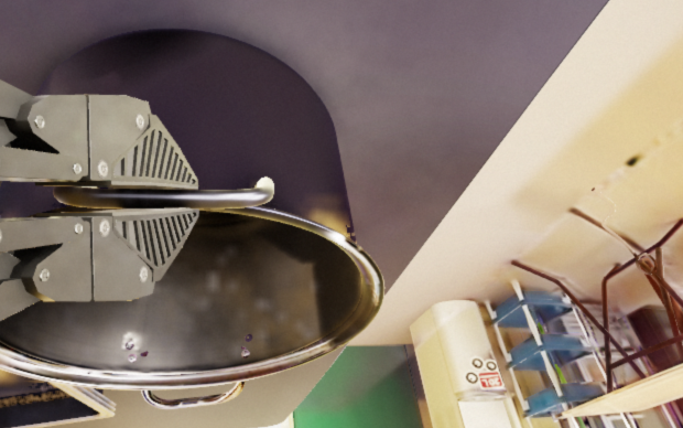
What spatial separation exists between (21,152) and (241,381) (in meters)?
0.367

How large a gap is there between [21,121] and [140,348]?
35.2 cm

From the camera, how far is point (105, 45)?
29.9 centimetres

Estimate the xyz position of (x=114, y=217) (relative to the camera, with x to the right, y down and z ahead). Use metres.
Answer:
(-0.070, 0.001, 0.140)

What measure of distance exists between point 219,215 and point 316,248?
0.126 metres

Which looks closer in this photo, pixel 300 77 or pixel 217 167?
pixel 217 167

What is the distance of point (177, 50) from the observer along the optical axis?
0.294m

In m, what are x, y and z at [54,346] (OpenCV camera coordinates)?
(-0.222, 0.103, 0.355)

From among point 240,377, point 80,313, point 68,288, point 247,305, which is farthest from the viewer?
point 247,305

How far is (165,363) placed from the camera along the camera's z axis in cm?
41.3

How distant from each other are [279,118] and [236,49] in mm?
63

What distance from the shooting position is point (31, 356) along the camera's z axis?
0.335 metres

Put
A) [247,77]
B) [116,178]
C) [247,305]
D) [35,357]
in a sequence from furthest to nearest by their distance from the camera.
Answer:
[247,305] > [35,357] > [247,77] > [116,178]

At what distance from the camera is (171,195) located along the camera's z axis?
190mm

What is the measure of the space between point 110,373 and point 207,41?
0.921 feet

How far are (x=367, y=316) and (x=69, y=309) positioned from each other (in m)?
0.245

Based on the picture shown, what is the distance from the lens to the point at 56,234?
0.114m

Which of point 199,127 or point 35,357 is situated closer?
point 199,127

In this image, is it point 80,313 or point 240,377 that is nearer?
point 80,313

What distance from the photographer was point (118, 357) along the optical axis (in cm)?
39.4

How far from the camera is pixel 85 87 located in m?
0.277

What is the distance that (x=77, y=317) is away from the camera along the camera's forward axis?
383 mm

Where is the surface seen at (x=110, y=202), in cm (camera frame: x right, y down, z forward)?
(-9.3, -0.5, 18.4)
